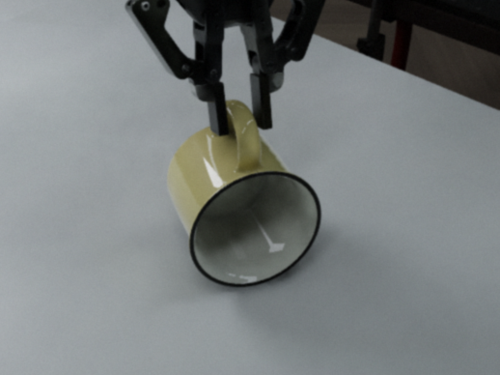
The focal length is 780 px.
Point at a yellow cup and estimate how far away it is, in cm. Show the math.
Location: (272, 210)
Opposite edges: (184, 141), (288, 270)
Size in the image = sqrt((288 - 184)^2 + (270 - 141)^2) = 166 px
True size ≈ 12.0 cm
Distance = focal length * true size / size in the image = 780 * 12.0 / 166 = 56.4 cm
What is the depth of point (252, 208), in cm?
61.7
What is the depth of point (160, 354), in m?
0.514
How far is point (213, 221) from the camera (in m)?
0.614
